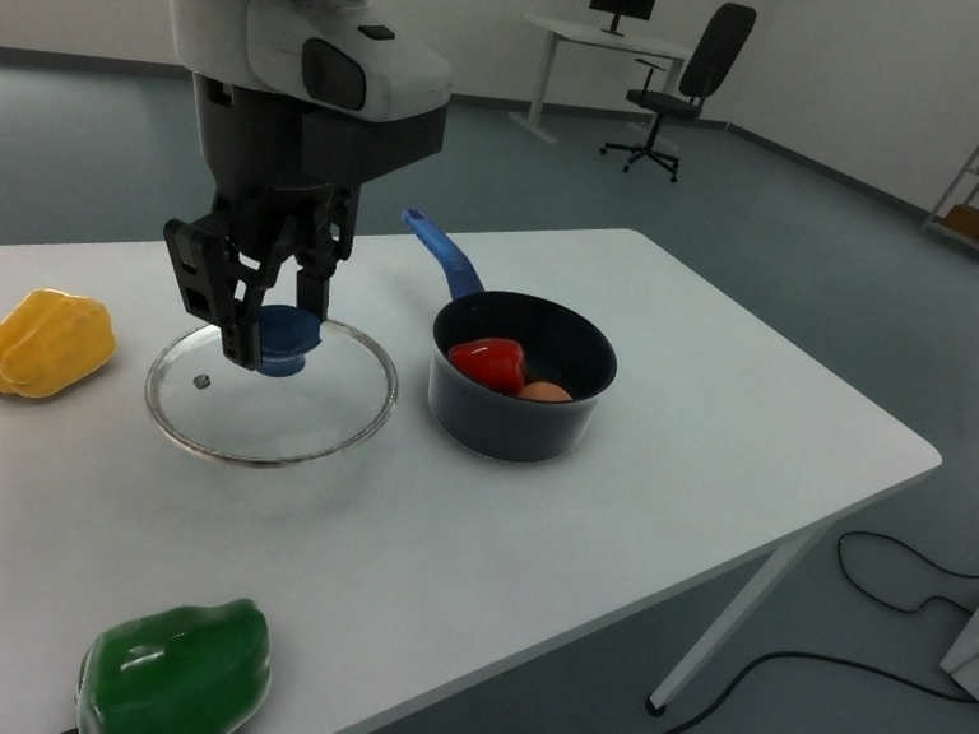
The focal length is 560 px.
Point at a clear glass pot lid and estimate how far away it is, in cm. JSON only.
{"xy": [326, 391], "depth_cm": 38.9}
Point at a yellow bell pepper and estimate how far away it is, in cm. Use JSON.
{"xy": [80, 337], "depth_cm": 45.5}
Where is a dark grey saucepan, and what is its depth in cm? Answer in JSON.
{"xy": [575, 365], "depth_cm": 59.2}
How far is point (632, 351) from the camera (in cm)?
70.2
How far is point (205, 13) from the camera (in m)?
0.236
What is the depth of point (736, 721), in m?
1.117
